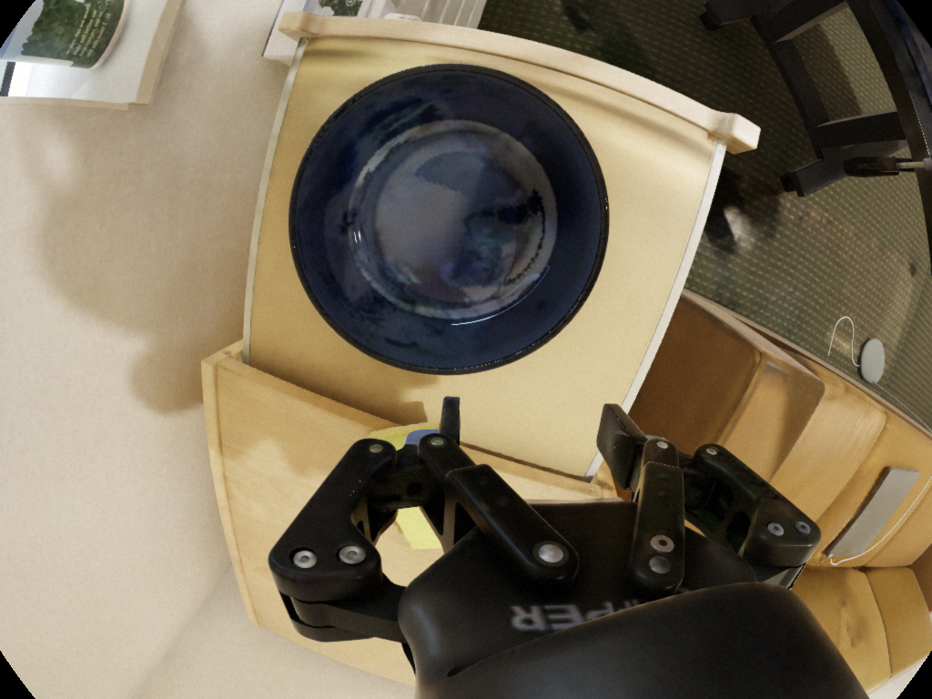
How far must the arm move sideways so the gripper is aligned with the dark blue bowl seen at (384, 207) (m)? Use signs: + is right.
-0.089
Tell me how far the end effector's fingertips are from the spot at (140, 250). (Unit: m)
0.384
To center the gripper on the spot at (277, 460), go left or right?
left
Along the approach axis only, how far from the fingertips to the dark blue bowl seen at (384, 207) (m)?
0.119
What's the move from fingertips to the spot at (503, 216), per gripper axis (m)? Use signs: + is right and down and forward.
-0.005, -0.092, 0.108
